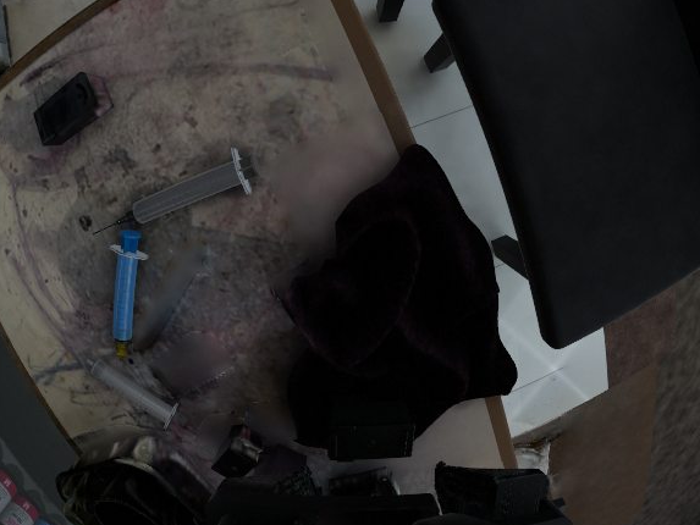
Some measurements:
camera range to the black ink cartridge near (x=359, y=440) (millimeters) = 239
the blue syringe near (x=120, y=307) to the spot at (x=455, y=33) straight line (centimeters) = 46
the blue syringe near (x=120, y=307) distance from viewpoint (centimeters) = 24
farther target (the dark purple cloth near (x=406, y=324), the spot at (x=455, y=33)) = spot at (x=455, y=33)
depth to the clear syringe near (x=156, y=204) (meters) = 0.22
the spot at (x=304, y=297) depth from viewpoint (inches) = 9
